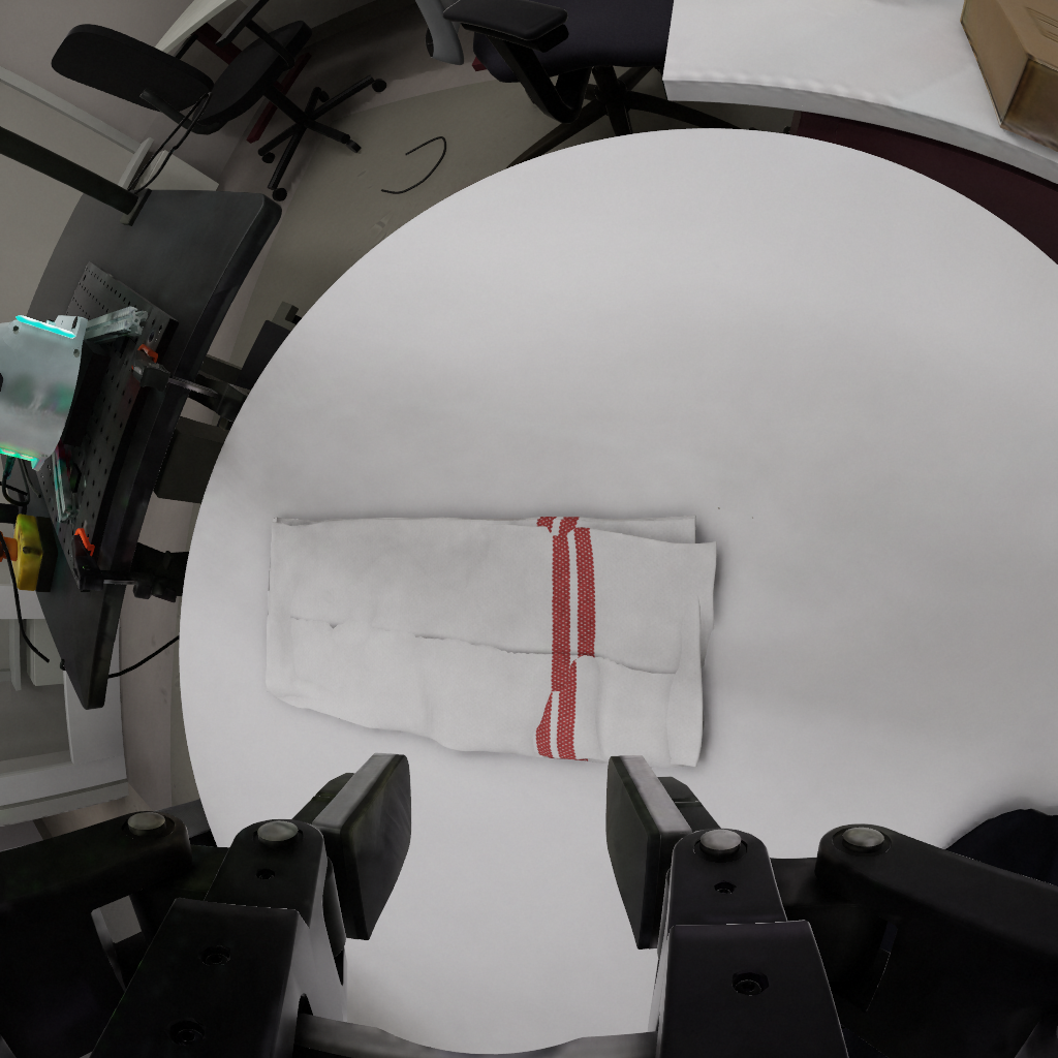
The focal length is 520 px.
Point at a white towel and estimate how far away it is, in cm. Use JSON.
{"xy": [613, 620], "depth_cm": 27.6}
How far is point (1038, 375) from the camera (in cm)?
19.6
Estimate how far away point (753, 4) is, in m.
0.270
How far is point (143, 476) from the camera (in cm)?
39.6
